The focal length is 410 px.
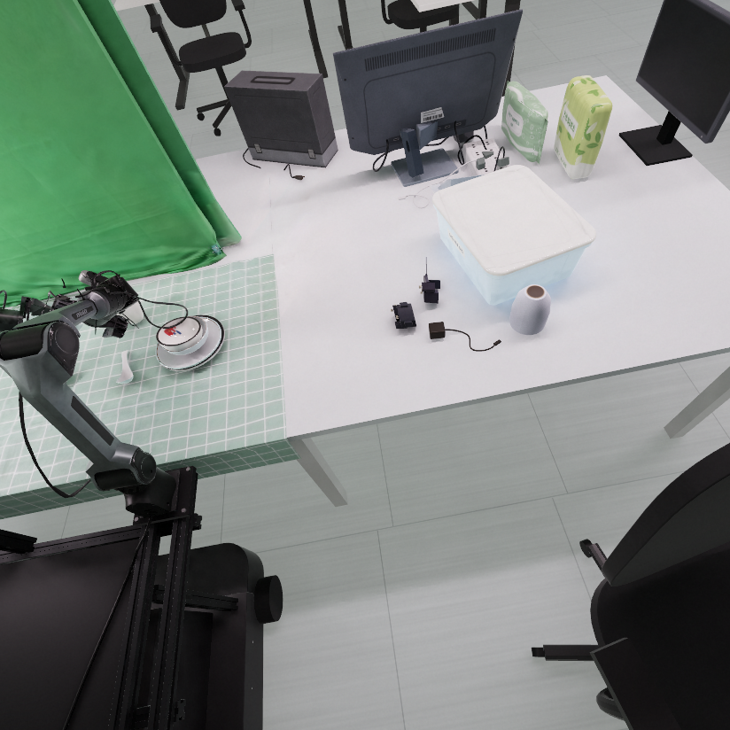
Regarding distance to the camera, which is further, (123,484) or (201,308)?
(201,308)

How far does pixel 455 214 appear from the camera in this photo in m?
1.102

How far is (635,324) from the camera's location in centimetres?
98.7

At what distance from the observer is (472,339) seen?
3.407 ft

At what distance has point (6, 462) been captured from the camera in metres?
1.051

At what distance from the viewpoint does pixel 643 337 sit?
0.963m

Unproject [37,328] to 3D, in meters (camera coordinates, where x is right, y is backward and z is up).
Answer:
(-0.512, -0.676, 0.057)

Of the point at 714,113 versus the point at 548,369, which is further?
the point at 714,113

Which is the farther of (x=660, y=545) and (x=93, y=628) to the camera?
(x=93, y=628)

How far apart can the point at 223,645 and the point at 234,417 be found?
2.303 ft

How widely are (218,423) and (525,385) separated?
74.3 centimetres

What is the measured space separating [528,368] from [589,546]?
764 millimetres

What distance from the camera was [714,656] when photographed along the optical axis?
817mm

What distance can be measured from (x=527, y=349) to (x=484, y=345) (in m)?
0.105

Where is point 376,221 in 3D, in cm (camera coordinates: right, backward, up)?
(4.2, -135.6, 47.2)

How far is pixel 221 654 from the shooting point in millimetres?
1175

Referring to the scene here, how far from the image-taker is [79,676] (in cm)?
80.1
